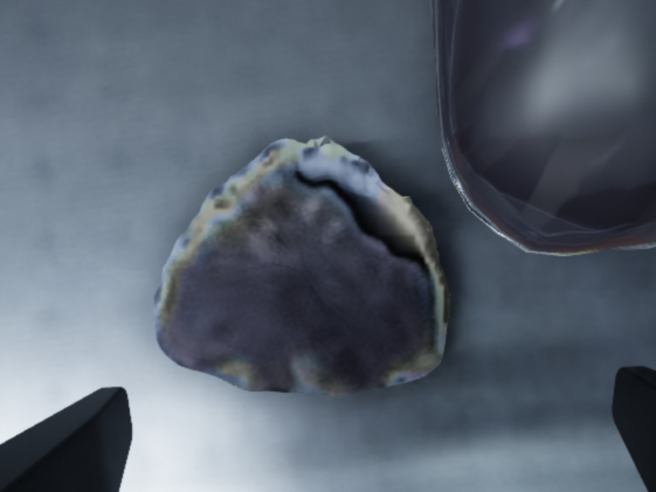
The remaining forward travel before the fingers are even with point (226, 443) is six centimetres.
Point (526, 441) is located nine centimetres from the end effector's fingertips.
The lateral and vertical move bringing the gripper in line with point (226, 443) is four centimetres to the left and five centimetres down.
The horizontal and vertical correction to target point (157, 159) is six centimetres to the left and three centimetres up.
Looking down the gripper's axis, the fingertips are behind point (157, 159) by ten centimetres.
